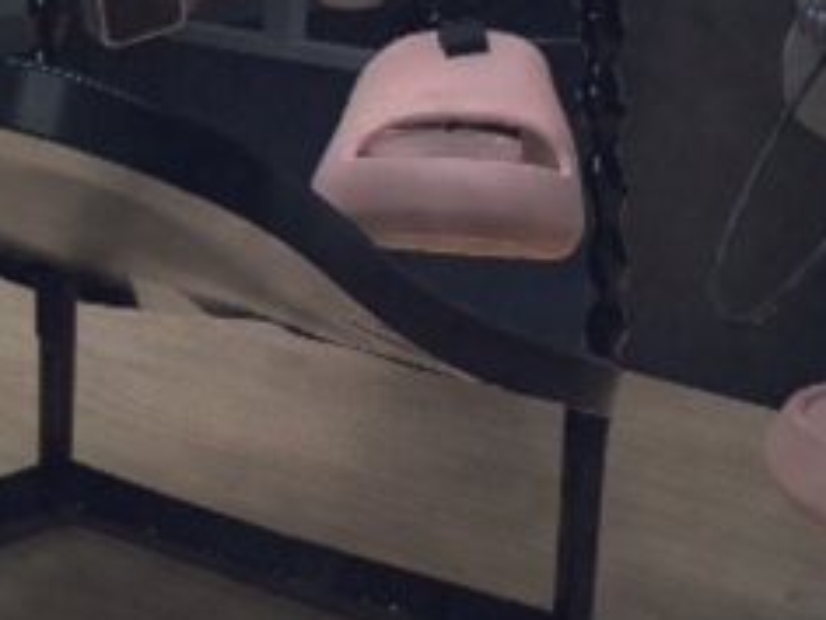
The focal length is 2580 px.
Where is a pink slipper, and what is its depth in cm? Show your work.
Location: (463, 190)
Endpoints: (336, 135), (573, 148)
Span in the image = √((573 − 336)² + (148 − 135)²) = 237 px
Real span ≈ 9.6 cm
Depth = focal length × real span ÷ span in the image = 2580 × 9.6 ÷ 237 = 104.5 cm
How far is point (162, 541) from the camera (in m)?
0.967
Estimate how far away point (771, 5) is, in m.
1.224
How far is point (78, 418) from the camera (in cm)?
113.1
